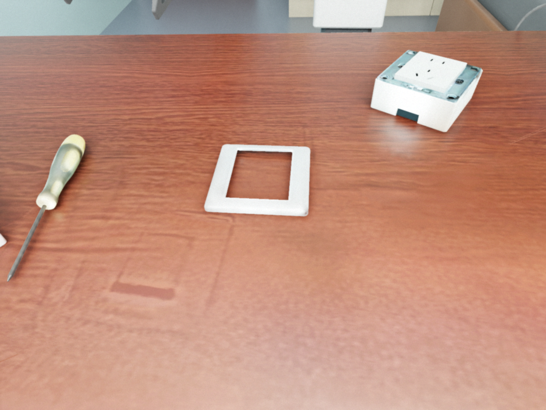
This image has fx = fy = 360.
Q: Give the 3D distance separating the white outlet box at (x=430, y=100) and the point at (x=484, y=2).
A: 1.587 m
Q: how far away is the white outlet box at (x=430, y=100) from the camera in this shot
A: 0.357 m
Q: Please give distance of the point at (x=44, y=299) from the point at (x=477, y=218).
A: 0.330 m
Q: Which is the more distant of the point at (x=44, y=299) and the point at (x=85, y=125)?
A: the point at (x=85, y=125)
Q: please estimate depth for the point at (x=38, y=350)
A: 0.225 m
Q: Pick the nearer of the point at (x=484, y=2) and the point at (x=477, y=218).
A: the point at (x=477, y=218)
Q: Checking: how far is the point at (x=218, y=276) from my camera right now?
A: 0.258 m
